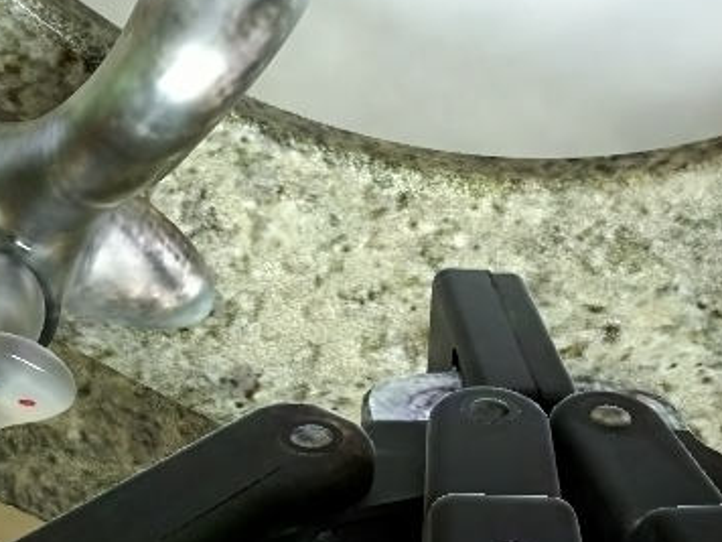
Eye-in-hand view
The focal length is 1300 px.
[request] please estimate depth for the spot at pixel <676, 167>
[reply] Around 17.1 inches.
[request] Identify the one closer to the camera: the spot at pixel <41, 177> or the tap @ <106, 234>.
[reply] The spot at pixel <41, 177>.
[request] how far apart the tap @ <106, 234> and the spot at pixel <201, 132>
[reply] Around 4.1 inches.
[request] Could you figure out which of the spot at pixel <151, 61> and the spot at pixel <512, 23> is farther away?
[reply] The spot at pixel <512, 23>.
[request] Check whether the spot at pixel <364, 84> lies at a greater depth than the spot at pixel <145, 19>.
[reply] Yep.
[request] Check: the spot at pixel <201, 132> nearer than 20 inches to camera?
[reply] Yep.
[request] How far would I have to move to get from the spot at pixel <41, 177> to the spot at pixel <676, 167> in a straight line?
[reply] Around 8.3 inches.
